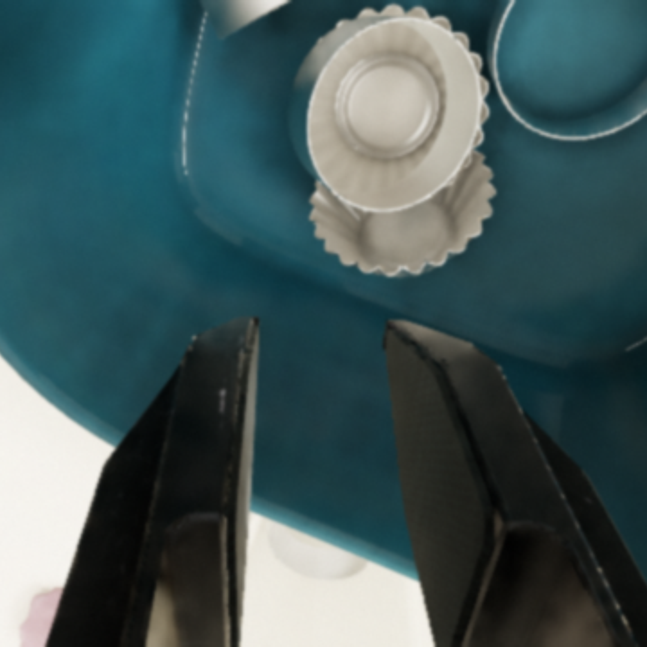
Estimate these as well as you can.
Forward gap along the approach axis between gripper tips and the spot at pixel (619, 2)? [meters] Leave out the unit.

0.096

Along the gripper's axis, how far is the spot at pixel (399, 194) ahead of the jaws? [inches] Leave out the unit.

3.0

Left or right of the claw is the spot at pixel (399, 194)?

right

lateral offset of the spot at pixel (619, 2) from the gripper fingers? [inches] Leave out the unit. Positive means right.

3.3

